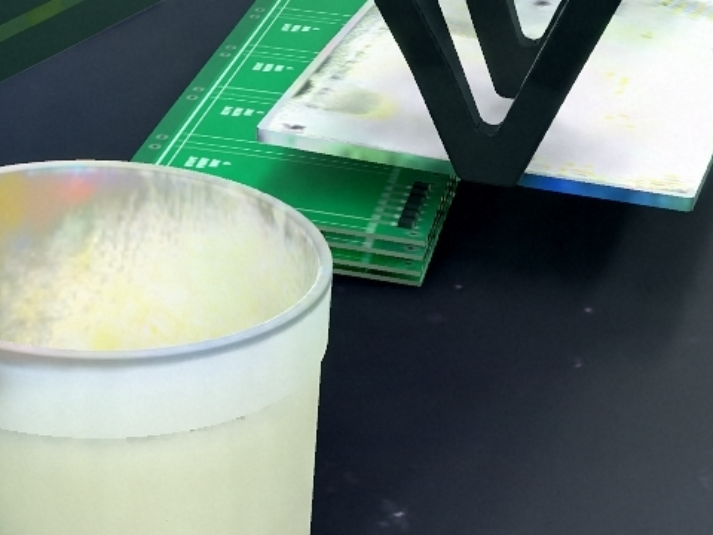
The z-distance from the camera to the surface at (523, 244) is 54.1 centimetres.
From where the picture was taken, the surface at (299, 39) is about 63.5 centimetres away.
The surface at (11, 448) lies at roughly 34.4 centimetres from the camera.
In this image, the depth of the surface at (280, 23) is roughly 64.8 centimetres.
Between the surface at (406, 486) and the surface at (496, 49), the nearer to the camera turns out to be the surface at (406, 486).
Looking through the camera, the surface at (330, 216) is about 51.5 centimetres away.
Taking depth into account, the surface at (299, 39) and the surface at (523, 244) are 12.8 centimetres apart.
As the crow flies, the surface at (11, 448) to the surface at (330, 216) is 18.3 centimetres.
